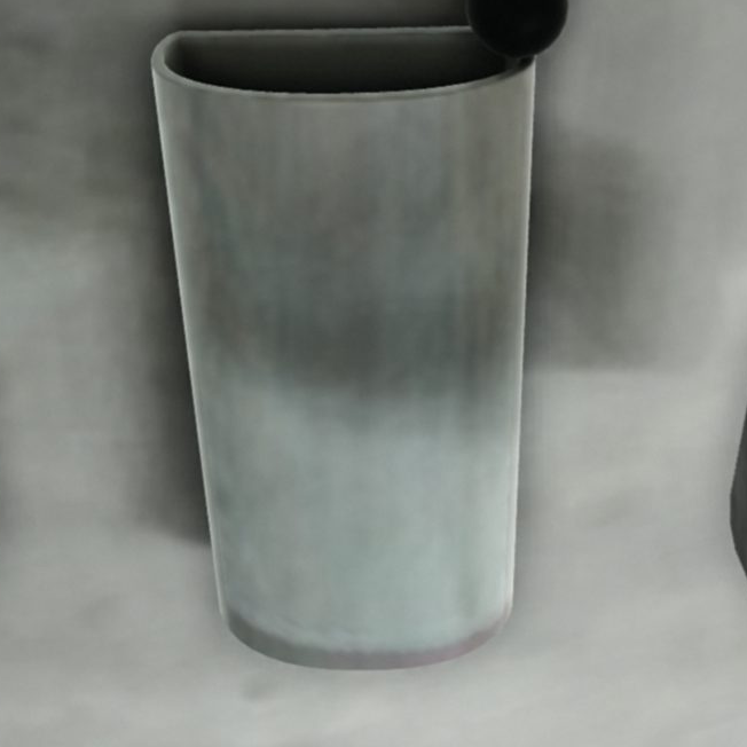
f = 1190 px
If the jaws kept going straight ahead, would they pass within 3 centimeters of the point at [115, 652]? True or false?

False.

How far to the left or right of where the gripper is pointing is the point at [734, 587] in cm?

3.7 centimeters to the right.

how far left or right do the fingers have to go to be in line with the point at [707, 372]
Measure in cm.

3.1 centimeters to the right.

